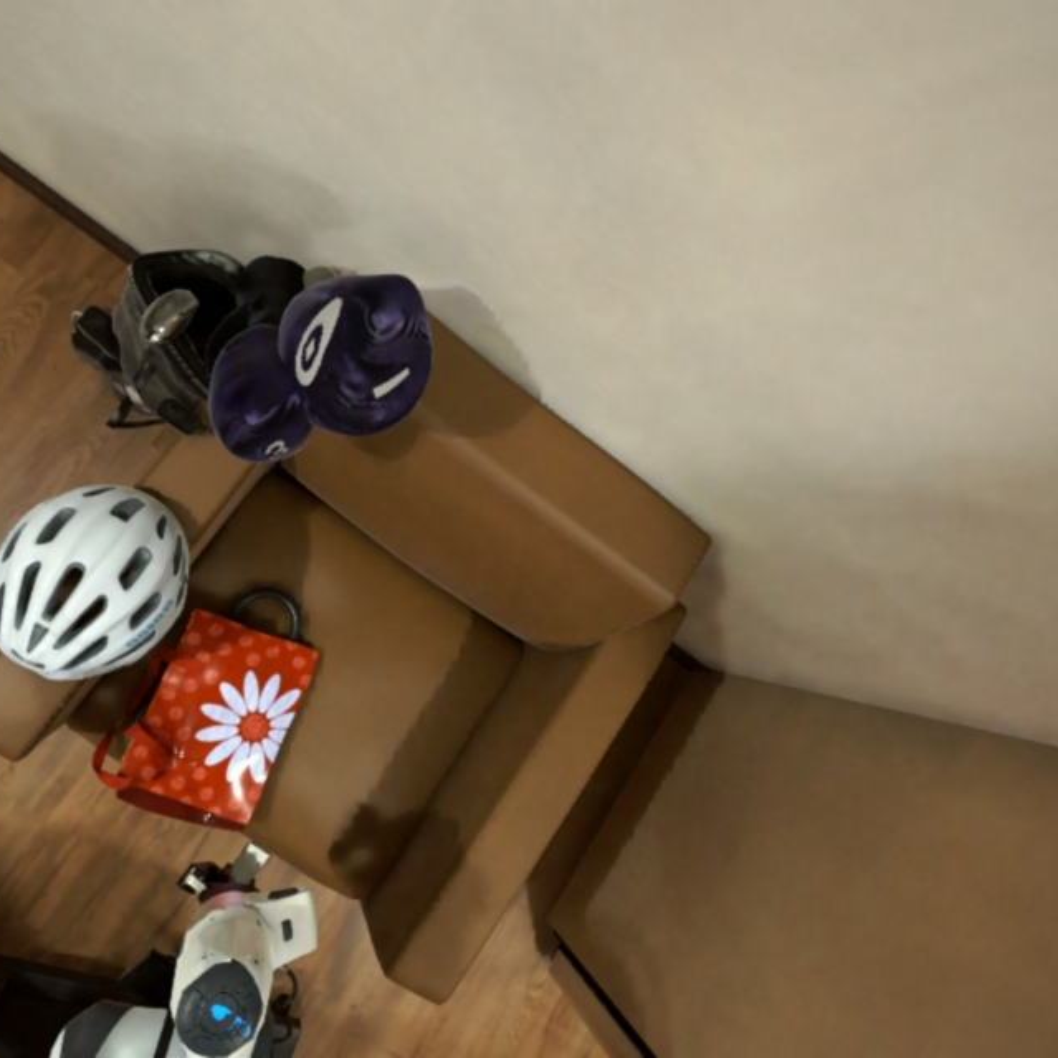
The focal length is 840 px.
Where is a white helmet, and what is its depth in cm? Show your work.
Pixel: (88, 518)
Endpoints: (87, 486), (87, 677)
Apparent span = 677 - 486 = 191 px
Actual span: about 22.9 cm
Depth = focal length * actual span / apparent span = 840 * 22.9 / 191 = 100.7 cm
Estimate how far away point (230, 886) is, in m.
0.92
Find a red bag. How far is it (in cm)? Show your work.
Pixel: (237, 710)
Endpoints: (159, 814), (241, 625)
Apparent span = sqrt((241 - 159)^2 + (814 - 625)^2) = 206 px
Actual span: about 29.5 cm
Depth = focal length * actual span / apparent span = 840 * 29.5 / 206 = 120.3 cm
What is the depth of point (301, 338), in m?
0.81
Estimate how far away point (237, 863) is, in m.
1.05
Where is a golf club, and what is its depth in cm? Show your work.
Pixel: (257, 392)
Endpoints: (208, 400), (289, 371)
Apparent span = sqrt((289 - 208)^2 + (400 - 371)^2) = 86 px
Actual span: about 8.5 cm
Depth = focal length * actual span / apparent span = 840 * 8.5 / 86 = 83.0 cm
